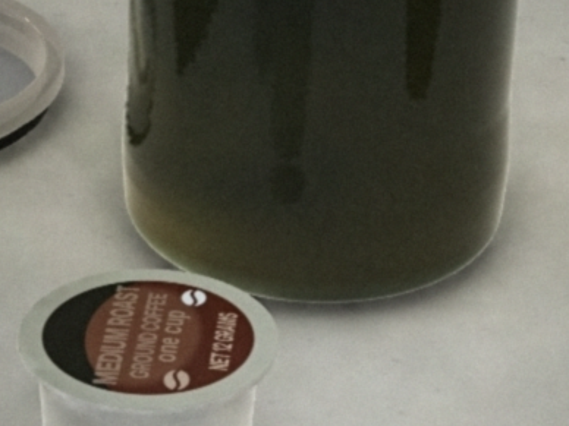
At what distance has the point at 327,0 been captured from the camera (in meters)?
0.540

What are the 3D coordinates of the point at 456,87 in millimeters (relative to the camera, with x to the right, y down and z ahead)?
(38, -28, 562)

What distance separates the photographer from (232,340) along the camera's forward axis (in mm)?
481

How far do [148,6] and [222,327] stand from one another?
0.107 meters

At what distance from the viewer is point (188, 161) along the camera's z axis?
0.571 metres

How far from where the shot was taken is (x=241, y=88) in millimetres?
554

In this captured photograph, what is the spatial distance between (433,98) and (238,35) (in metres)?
0.046

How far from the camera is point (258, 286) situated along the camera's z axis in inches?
22.70

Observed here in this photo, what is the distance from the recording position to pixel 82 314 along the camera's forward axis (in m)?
0.487

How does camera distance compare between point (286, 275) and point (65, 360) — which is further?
point (286, 275)

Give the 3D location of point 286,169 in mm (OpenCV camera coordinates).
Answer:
(0, -10, 561)

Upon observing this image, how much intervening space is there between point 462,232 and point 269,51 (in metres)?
0.069

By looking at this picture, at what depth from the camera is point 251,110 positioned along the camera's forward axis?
21.89 inches

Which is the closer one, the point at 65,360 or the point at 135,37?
the point at 65,360

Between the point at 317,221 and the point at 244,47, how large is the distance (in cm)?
4.4

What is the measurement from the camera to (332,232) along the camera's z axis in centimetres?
56.7

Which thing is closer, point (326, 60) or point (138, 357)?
point (138, 357)
